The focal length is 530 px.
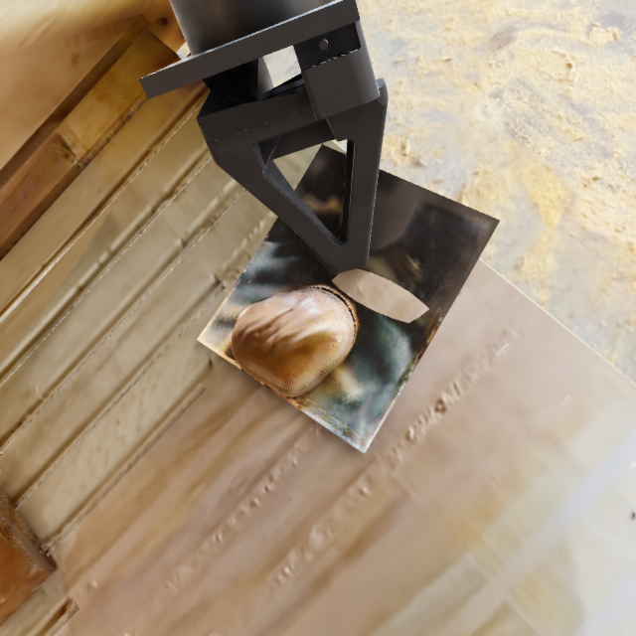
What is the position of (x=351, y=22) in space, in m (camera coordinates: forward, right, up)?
(0.142, 0.009, 0.080)

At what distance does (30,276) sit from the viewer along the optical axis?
0.297 meters

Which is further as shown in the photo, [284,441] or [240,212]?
[240,212]

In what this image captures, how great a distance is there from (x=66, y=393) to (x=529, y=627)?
0.767ft

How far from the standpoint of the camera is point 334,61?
14.9cm

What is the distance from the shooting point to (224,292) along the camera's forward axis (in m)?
0.258

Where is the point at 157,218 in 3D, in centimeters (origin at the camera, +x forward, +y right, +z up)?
(28.0, -8.5, 5.3)

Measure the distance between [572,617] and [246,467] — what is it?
13.7cm

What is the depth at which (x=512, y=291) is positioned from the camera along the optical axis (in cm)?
21.7

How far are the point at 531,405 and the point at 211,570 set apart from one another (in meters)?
0.152

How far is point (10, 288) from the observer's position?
0.984 ft

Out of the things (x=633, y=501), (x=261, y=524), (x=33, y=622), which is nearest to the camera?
(x=633, y=501)

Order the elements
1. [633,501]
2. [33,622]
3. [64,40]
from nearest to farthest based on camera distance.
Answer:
[633,501], [33,622], [64,40]

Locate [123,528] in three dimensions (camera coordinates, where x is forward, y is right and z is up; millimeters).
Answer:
(246, -91, -98)

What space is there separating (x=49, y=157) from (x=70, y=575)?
22.7 cm

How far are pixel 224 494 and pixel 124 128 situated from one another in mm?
210

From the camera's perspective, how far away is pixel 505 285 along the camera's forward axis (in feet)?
0.717

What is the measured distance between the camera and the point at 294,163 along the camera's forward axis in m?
0.262

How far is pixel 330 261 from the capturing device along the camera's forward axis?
233mm

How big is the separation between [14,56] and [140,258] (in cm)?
18.8

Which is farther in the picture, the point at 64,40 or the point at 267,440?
the point at 64,40

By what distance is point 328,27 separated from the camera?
5.64 inches

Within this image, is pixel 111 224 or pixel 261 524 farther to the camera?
pixel 111 224
